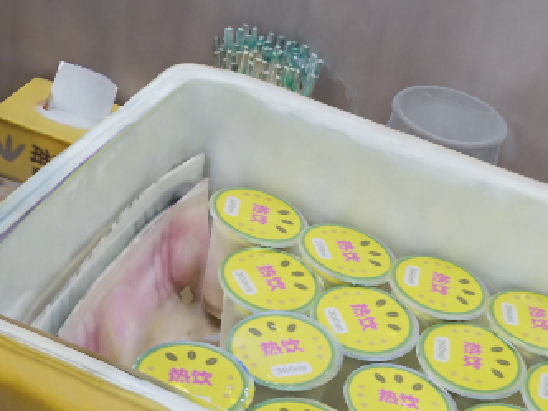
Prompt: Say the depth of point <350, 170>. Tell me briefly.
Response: Roughly 1.074 m.

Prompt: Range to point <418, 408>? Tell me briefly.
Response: Maybe 0.910 m.

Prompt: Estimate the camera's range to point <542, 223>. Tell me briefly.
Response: 1.023 m.

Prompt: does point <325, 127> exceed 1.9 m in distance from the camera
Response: No

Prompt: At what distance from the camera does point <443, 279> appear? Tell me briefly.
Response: Depth: 1.044 m.

